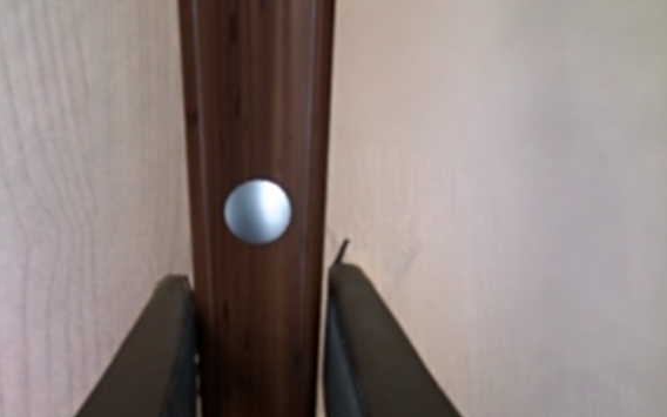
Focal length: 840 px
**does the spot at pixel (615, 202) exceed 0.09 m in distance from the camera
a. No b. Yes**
b

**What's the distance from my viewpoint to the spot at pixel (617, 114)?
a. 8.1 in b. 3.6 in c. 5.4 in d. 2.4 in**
a

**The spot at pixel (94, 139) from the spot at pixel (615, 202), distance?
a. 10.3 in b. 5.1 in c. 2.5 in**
b

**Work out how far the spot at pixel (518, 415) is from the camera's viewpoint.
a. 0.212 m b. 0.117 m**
a

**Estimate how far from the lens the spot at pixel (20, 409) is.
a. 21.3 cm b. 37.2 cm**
a

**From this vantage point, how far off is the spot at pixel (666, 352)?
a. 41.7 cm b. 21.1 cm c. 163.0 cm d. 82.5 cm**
b

